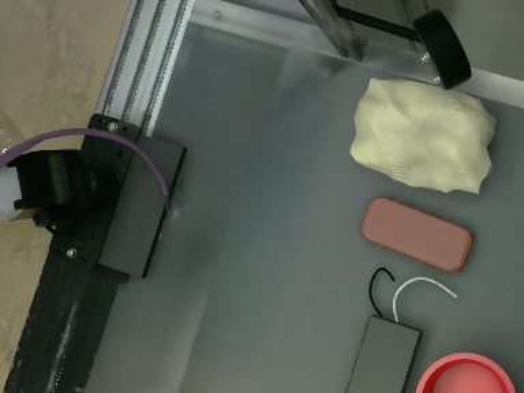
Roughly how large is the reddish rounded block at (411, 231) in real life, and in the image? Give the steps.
True size: about 13.9 cm
Endpoints: (365, 213), (469, 254)
Size in pixels = sqrt((469 - 365)^2 + (254 - 213)^2) = 112 px
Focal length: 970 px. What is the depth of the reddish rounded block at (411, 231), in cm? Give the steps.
Distance = focal length * true size / size in pixels = 970 * 13.9 / 112 = 120.4 cm
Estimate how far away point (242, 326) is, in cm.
125.3
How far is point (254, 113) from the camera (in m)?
1.274
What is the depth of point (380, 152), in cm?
116.7
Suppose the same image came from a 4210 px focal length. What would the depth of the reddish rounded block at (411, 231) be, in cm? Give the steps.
Distance = focal length * true size / size in pixels = 4210 * 13.9 / 112 = 522.5 cm
